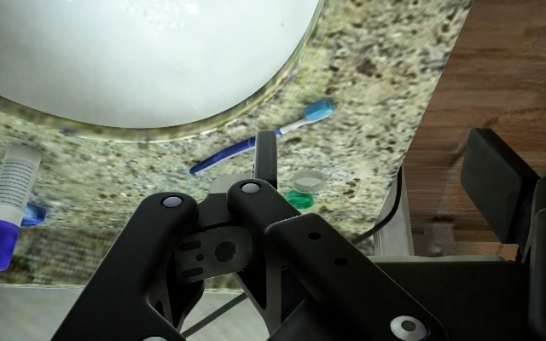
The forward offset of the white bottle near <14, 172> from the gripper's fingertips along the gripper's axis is twenty-five centimetres.
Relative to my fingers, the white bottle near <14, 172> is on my left.
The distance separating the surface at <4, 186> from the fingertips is forty centimetres.
